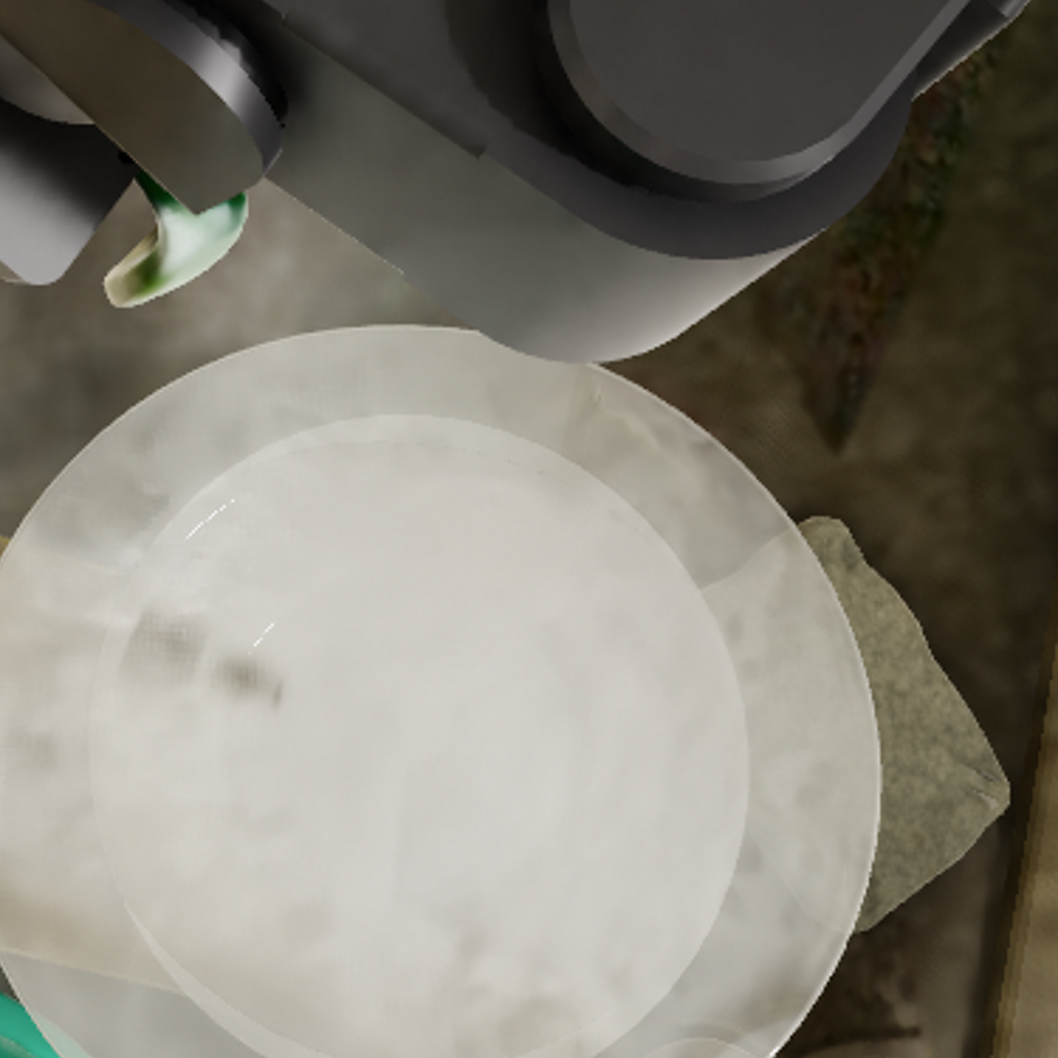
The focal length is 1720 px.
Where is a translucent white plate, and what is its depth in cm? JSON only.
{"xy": [382, 932], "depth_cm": 41.1}
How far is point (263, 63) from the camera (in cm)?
22.4
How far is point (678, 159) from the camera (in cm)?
19.8
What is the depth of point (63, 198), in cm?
31.5
